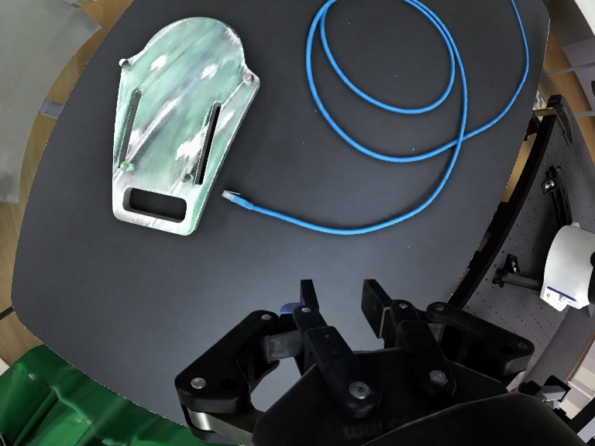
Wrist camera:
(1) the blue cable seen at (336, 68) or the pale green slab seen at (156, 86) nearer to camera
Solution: I'd say the pale green slab.
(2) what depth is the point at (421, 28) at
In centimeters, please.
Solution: Close to 33.6 centimeters.
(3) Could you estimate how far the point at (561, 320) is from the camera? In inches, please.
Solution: Roughly 19.5 inches from the viewpoint.
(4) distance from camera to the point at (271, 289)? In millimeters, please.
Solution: It's about 368 millimeters away.
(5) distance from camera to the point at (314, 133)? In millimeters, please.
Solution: Maybe 342 millimeters.
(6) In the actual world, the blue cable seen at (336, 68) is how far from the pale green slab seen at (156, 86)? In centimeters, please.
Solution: Looks like 23.2 centimeters.
